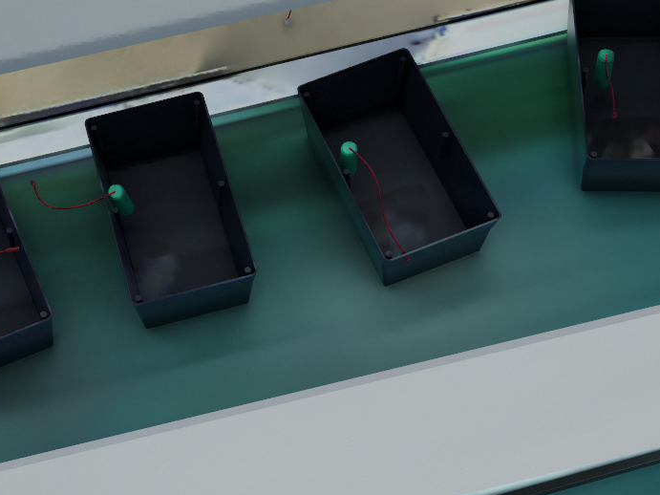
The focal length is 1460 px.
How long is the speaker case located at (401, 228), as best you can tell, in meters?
about 0.28 m
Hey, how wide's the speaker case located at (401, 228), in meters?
about 0.16 m
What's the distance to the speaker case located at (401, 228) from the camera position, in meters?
about 1.83 m
